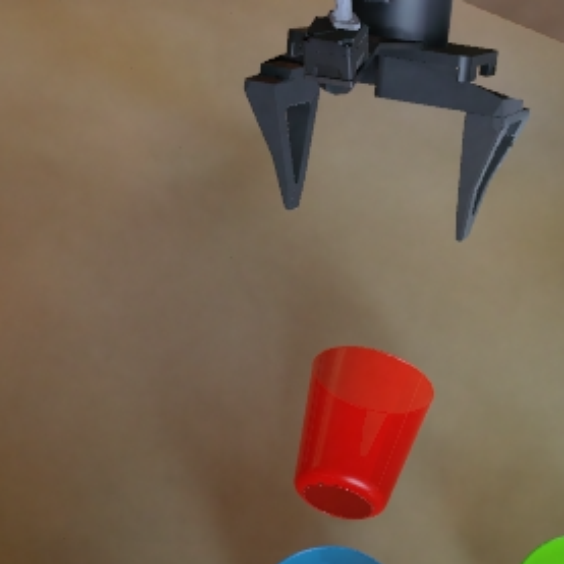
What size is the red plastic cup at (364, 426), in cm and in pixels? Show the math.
Real size ≈ 10.2 cm
Endpoints: (350, 519), (377, 350)
Size in the image = √((377 − 350)² + (519 − 350)²) = 171 px
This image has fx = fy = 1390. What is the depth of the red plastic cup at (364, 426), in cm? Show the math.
Distance = focal length × real size / size in the image = 1390 × 10.2 / 171 = 82.9 cm
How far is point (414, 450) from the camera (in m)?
0.87
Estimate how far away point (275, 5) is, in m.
1.13
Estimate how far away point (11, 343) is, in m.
0.92
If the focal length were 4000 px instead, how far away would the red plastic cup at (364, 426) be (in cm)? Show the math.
Distance = focal length × real size / size in the image = 4000 × 10.2 / 171 = 238.6 cm
